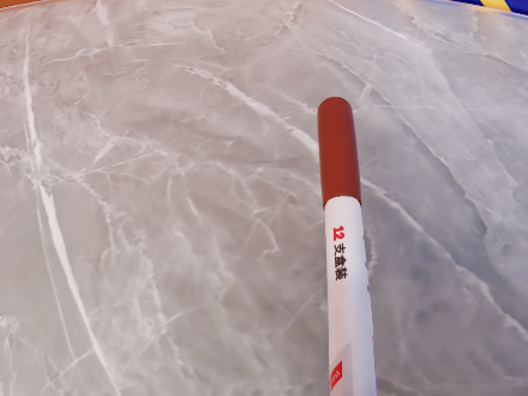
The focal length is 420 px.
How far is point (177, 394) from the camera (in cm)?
13.1
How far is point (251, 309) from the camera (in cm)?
15.1
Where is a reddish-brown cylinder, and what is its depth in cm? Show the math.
Position in the image: (335, 120)
Edges: (319, 154), (357, 150)
Apparent size = sqrt((357 - 319)^2 + (154 - 150)^2) = 38 px
True size: about 1.1 cm
Depth = focal length * true size / apparent size = 420 * 1.1 / 38 = 12.2 cm
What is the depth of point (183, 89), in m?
0.232
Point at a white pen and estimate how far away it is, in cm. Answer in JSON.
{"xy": [359, 393], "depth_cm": 7.8}
